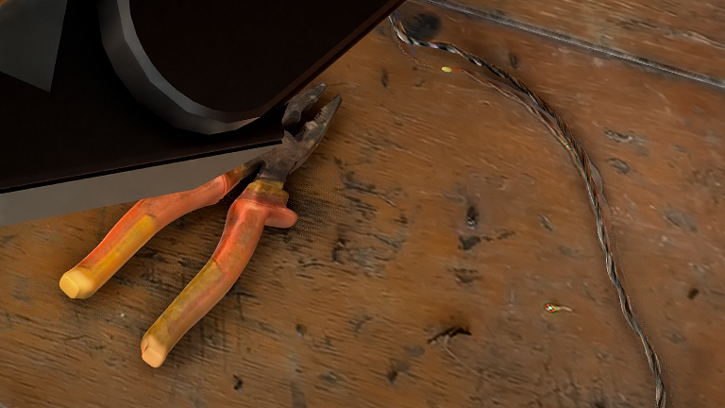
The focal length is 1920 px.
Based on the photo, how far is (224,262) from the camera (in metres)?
1.026

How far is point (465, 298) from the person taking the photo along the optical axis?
42.93 inches

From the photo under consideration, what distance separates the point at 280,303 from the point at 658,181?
27.4 centimetres

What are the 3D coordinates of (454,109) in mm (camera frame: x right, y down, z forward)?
(56, -57, 1161)

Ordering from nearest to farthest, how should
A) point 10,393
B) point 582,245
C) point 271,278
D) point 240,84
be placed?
1. point 240,84
2. point 10,393
3. point 271,278
4. point 582,245

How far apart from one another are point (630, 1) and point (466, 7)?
121 millimetres

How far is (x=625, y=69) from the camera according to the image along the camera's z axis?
122.5cm

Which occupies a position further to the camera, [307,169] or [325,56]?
[307,169]

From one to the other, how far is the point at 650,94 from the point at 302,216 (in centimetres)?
26.9

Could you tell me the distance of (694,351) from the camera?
3.689 ft

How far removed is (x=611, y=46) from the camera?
1231 mm

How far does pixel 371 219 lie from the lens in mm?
1098

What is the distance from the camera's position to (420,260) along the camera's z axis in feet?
3.589

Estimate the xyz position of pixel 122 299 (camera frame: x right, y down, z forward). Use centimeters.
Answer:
(-12.7, 5.1, 101.7)

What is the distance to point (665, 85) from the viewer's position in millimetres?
1229

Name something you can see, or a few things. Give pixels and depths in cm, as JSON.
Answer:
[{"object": "dark twisted cable", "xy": [548, 110], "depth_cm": 116.7}]

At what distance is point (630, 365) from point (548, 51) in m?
0.220

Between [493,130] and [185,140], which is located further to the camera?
[493,130]
